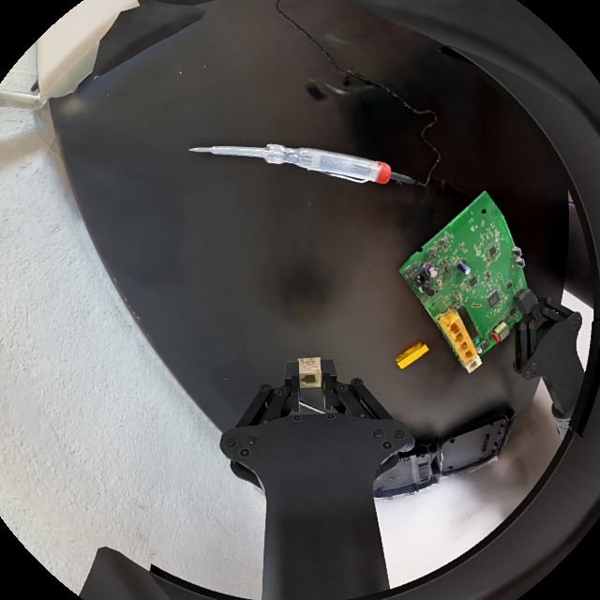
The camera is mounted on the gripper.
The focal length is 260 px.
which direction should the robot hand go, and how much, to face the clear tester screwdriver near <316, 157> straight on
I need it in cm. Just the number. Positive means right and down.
0.4, -13.2
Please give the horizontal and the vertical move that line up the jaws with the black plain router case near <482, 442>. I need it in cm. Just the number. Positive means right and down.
29.3, 22.4
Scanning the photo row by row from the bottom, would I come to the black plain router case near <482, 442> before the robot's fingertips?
yes
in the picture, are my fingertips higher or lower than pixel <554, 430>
higher
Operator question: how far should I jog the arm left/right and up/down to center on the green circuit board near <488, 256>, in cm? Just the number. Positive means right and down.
15.2, -7.4
